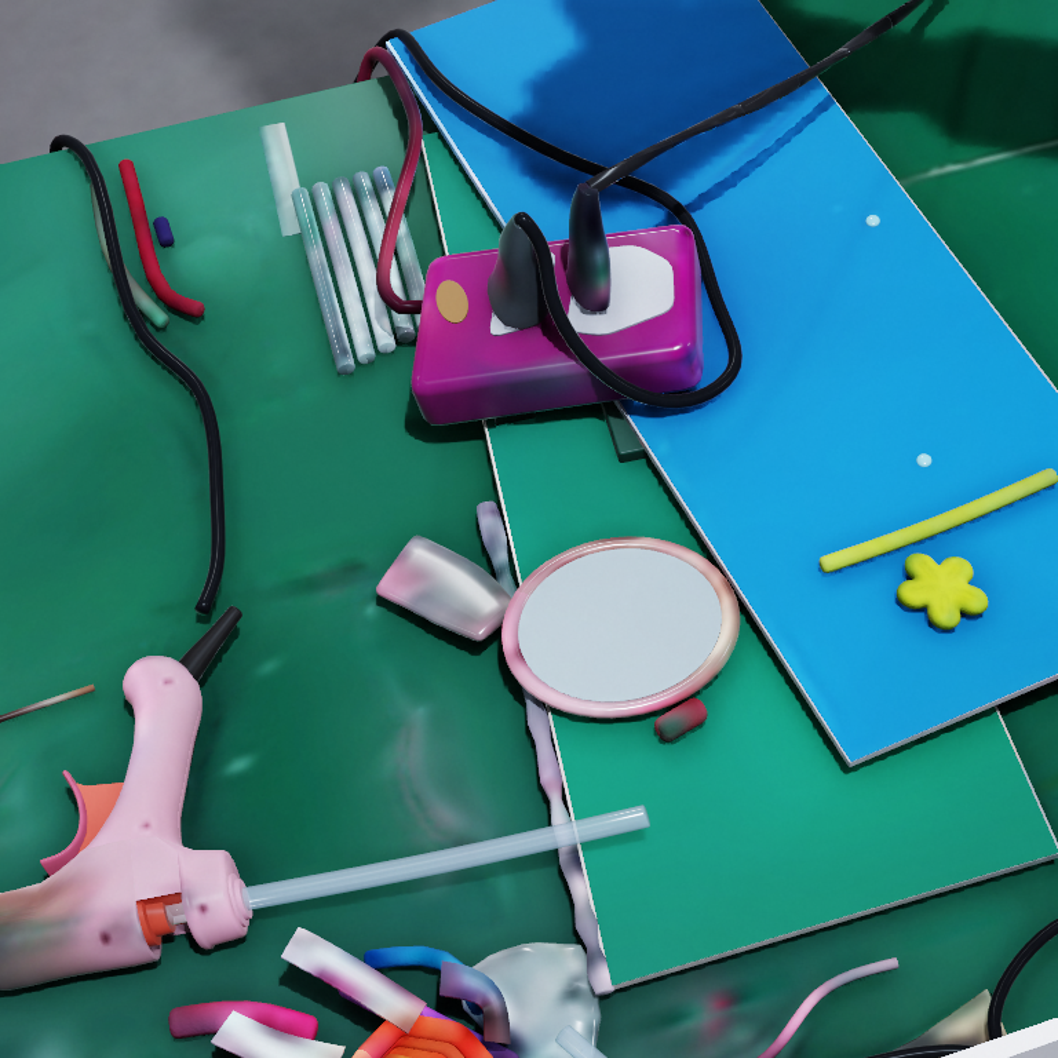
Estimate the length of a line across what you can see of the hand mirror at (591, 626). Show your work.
Physical size ≈ 11.0 cm
Edge pixels: (439, 626), (739, 626)
Size in pixels = 739 - 439 = 300 px
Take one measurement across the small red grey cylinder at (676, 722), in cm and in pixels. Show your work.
Physical size ≈ 2.0 cm
Edge pixels: (657, 734), (705, 705)
Size in pixels = √((705 - 657)² + (734 - 705)²) = 56 px
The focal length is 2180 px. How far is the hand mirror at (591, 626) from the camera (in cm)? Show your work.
Distance from the camera = focal length × physical size / size in pixels = 2180 × 11.0 / 300 = 79.9 cm
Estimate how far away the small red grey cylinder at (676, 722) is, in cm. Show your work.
Distance from the camera = focal length × physical size / size in pixels = 2180 × 2.0 / 56 = 77.9 cm
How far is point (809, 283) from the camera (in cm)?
87.3
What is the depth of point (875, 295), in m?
0.867
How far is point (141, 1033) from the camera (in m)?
0.734
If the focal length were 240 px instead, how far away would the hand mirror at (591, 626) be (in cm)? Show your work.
Distance from the camera = focal length × physical size / size in pixels = 240 × 11.0 / 300 = 8.8 cm
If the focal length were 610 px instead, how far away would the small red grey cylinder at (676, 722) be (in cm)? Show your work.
Distance from the camera = focal length × physical size / size in pixels = 610 × 2.0 / 56 = 21.8 cm
